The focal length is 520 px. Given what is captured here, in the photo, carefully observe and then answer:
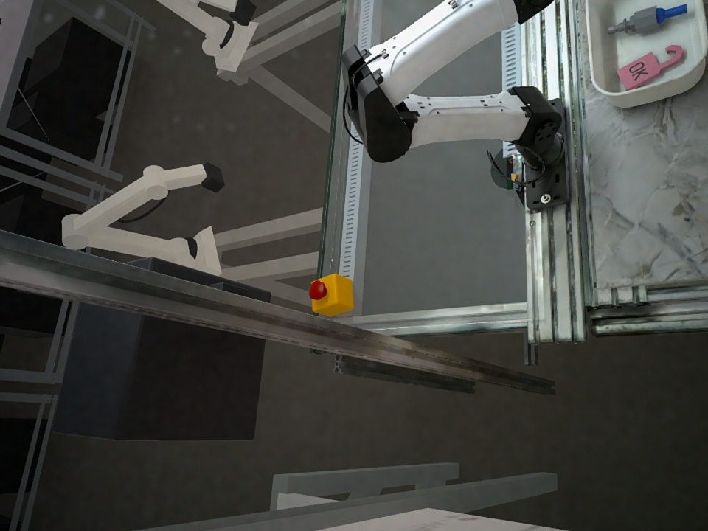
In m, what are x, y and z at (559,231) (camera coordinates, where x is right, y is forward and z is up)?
(0.344, 0.845, 0.056)

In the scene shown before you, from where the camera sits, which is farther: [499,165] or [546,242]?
[499,165]

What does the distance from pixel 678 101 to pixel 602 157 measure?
0.13m

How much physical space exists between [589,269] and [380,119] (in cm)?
42.5

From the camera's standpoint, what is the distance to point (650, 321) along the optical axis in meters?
0.76

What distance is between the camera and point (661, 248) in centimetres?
73.8

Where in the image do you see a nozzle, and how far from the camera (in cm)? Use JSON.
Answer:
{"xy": [641, 23], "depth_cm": 81.6}

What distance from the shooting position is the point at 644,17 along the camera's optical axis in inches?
31.85

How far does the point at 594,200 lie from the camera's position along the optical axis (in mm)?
821

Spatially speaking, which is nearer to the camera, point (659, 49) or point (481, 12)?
point (481, 12)

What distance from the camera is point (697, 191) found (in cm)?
72.7

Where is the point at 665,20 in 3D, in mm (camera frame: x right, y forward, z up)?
(514, 821, 404)

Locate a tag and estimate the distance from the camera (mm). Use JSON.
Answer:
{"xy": [644, 66], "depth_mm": 814}

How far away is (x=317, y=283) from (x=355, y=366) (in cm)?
27.0

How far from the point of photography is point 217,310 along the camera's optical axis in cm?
62.1

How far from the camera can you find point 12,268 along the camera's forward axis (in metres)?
0.45

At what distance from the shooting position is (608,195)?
808 millimetres

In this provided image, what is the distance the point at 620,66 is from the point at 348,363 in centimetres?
80.6

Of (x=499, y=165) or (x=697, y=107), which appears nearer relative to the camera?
(x=697, y=107)
